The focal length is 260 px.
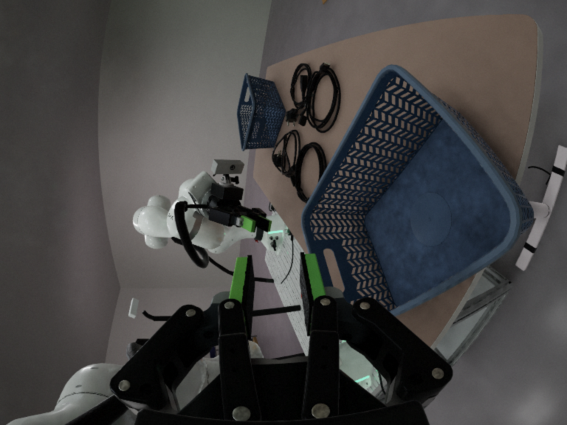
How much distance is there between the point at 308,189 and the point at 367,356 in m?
0.631

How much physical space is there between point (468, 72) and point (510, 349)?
1.228 m

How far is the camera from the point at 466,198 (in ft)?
0.885

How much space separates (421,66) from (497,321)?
1185 millimetres

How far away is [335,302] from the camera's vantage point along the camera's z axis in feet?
0.382

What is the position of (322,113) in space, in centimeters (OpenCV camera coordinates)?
(10.4, -26.0, 63.7)

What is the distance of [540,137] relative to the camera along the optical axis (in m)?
0.650

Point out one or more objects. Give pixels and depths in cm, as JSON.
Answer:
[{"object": "black coiled cable", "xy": [301, 121], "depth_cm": 66.7}, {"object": "blue plastic basket", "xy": [420, 227], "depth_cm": 34.5}]

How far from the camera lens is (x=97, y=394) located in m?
0.160

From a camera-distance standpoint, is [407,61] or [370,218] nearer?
[407,61]

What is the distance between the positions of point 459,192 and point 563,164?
34.74 inches

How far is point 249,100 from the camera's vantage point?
1.109m

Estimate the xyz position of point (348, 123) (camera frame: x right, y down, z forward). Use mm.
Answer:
(143, -194, 529)

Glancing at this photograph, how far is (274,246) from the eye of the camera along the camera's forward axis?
1.290m

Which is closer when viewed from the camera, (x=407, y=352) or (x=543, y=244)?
(x=407, y=352)

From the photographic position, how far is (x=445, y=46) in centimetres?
26.9

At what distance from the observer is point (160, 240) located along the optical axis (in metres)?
0.949

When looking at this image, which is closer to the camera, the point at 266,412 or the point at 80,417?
the point at 266,412
